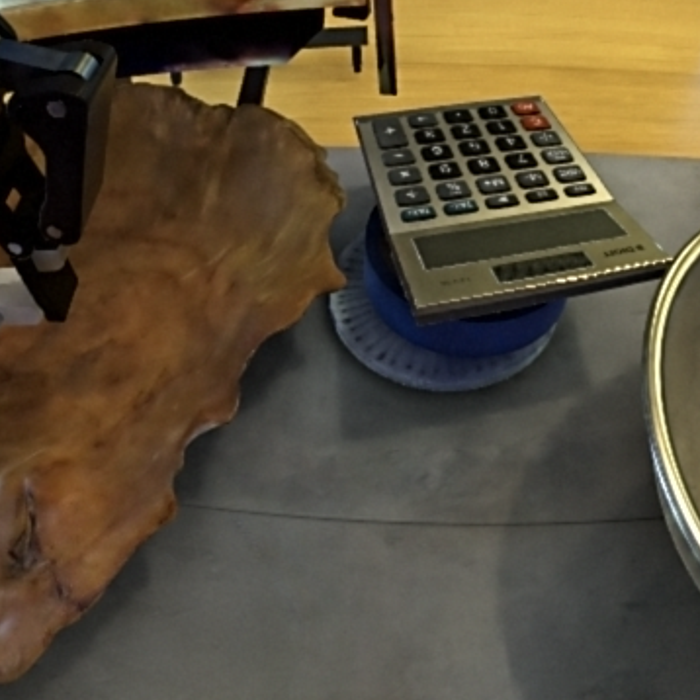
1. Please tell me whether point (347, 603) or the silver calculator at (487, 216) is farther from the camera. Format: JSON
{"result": "silver calculator at (487, 216)"}
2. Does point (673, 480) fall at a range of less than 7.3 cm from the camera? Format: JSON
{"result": false}
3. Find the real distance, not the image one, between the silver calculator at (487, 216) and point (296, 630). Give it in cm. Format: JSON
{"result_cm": 17.4}
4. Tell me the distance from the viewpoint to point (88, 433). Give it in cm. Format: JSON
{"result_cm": 24.6}
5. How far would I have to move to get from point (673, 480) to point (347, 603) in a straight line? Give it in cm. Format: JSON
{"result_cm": 11.8}
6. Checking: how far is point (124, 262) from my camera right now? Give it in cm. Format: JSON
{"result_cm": 30.5}
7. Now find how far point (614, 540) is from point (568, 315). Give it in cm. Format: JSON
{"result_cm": 10.7}
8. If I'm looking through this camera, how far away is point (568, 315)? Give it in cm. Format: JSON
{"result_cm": 28.4}
